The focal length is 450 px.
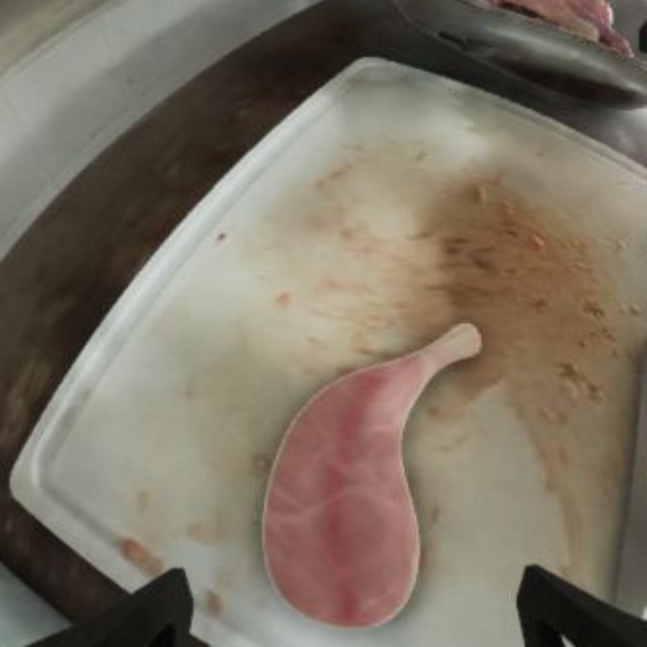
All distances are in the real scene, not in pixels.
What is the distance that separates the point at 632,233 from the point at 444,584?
30.8cm

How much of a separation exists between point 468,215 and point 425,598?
0.25 metres

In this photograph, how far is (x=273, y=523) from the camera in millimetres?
188

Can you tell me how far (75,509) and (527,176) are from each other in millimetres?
398

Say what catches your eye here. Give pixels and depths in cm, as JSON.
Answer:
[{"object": "pink chicken leg", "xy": [312, 505], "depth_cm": 18.6}]

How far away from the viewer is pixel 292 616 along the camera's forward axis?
18.2 centimetres

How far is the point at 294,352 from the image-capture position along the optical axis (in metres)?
0.25

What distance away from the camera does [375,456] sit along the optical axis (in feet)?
0.65

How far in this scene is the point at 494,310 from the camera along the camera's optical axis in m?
0.26

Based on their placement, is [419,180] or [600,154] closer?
[419,180]

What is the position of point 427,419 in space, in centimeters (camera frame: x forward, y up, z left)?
(23.1, -5.1, -5.6)

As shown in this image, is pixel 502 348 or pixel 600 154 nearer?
pixel 502 348

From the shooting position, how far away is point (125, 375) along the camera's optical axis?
250 millimetres

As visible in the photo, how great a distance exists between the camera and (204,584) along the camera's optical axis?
191 mm

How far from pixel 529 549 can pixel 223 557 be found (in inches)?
6.27

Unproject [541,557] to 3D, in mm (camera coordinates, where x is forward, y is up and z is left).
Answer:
(189, -118, -114)

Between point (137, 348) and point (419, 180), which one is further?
point (419, 180)

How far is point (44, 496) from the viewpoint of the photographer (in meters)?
0.21
